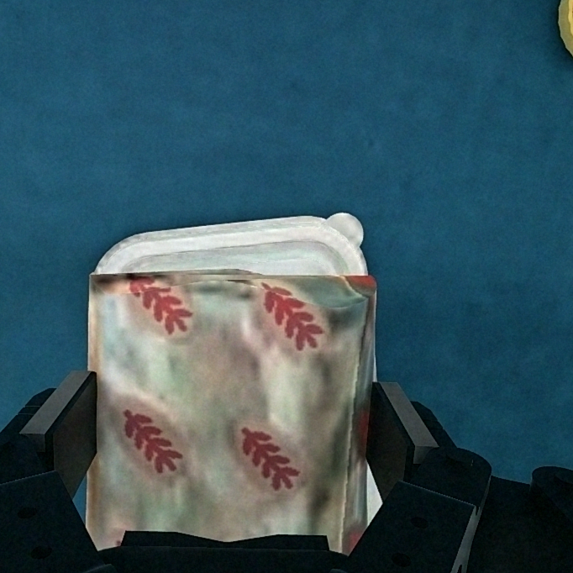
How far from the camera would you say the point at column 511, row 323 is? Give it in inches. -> 10.2 inches
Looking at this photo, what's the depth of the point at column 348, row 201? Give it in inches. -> 9.5 inches
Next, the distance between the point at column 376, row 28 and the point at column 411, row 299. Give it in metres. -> 0.118 metres
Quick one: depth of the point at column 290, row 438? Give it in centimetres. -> 13.5 centimetres
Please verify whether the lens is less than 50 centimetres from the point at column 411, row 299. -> yes
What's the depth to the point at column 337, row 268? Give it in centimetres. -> 24.6 centimetres
